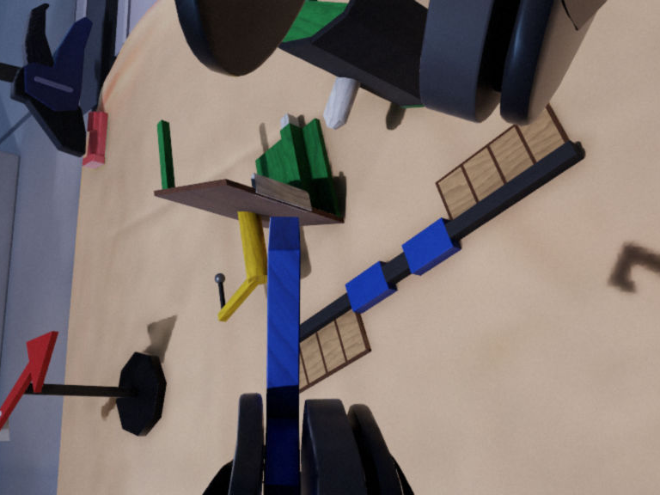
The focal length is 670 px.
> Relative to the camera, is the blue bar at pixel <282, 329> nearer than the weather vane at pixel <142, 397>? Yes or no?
Yes
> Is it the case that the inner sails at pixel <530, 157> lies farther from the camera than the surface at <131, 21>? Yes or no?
No
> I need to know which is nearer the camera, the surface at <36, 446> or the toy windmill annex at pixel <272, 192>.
The toy windmill annex at pixel <272, 192>
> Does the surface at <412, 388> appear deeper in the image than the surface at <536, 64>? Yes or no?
Yes
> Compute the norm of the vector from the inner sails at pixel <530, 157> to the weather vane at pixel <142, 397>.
Around 359 mm
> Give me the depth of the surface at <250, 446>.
Around 97 mm
